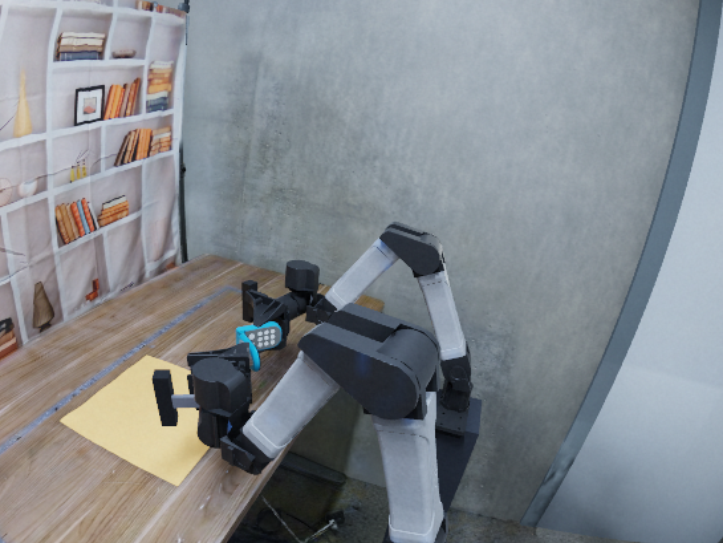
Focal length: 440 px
The teal rounded case at <267, 336> and the point at <713, 132> are 1.37 m apart.
From the viewpoint of this photo, the point at <670, 448> is 1.33 m away.
Of the point at <713, 132> and the teal rounded case at <267, 336>, the shallower in depth is the teal rounded case at <267, 336>.
The camera sees the point at <292, 483> at a depth of 1.72 m.
Of the pair the point at <158, 394> and the point at <671, 436>, the one farther out is the point at <671, 436>.
The point at <128, 246> appears at a camera distance of 1.25 m.
The point at <254, 3> appears at a camera distance of 1.33 m.
